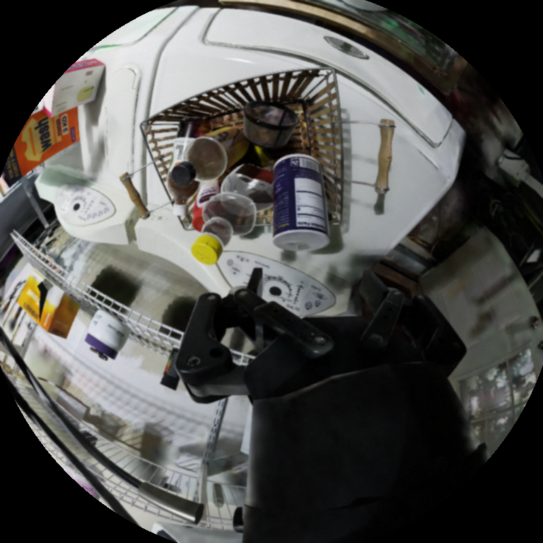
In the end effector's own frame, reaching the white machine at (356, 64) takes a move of one hundred thirteen millimetres right, three hundred thirty-three millimetres up and one hundred eighty-six millimetres forward.
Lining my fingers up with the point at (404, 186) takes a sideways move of two hundred thirty-four millimetres right.
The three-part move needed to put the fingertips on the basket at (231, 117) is one hundred eighteen millimetres left, two hundred twelve millimetres up and two hundred twenty-three millimetres forward.
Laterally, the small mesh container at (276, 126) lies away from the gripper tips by thirty-three millimetres left.
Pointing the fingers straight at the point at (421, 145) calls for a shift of two hundred forty-seven millimetres right and one hundred eighty-eight millimetres up.
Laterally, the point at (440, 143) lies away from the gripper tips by three hundred fifteen millimetres right.
